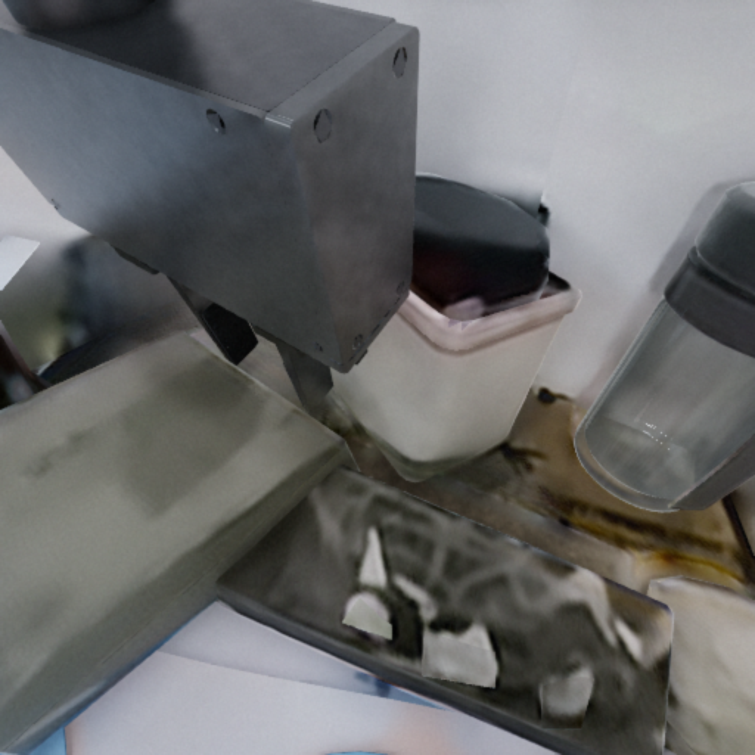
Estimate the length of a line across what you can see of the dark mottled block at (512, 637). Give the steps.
Actual size: about 16.1 cm
Edge pixels: (267, 532), (667, 704)
Size in pixels = sqrt((667 - 267)^2 + (704 - 532)^2) = 435 px
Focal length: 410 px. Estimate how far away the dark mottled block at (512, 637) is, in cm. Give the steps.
Depth = focal length * actual size / size in pixels = 410 * 16.1 / 435 = 15.2 cm
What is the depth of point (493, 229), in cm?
19.8
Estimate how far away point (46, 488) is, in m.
0.165
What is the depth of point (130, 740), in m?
0.139
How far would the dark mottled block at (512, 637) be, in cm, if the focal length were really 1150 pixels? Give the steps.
Depth = focal length * actual size / size in pixels = 1150 * 16.1 / 435 = 42.6 cm
